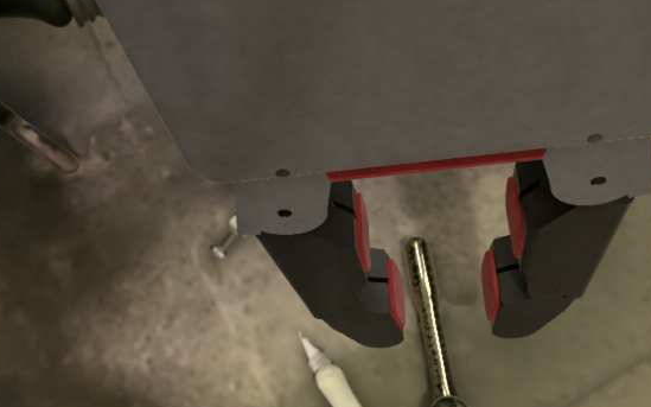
Input: What is the depth value of the point at x=56, y=70? Answer in a sentence.
Output: The point at x=56, y=70 lies at roughly 71.6 centimetres from the camera.
Input: Could you work out the distance between the white tube at x=346, y=401 and the small silver bolt at x=218, y=248? Answer in a sentence.
Output: Measured in 3D, the distance from the white tube at x=346, y=401 to the small silver bolt at x=218, y=248 is 15.1 centimetres.
Input: ok so the small silver bolt at x=218, y=248 and the white tube at x=346, y=401, which one is further away from the camera in this shot
Answer in a sentence.
Output: Out of the small silver bolt at x=218, y=248 and the white tube at x=346, y=401, the one further from the camera is the small silver bolt.
Input: Which object, the point at x=87, y=184 or the point at x=343, y=288, has more distance to the camera? Answer in a sentence.
Output: Between the point at x=87, y=184 and the point at x=343, y=288, the object deeper in the scene is the point at x=87, y=184.
Input: What's the depth of the point at x=540, y=212 in this frame? Tell me briefly.
Output: The point at x=540, y=212 is at a depth of 33.0 centimetres.
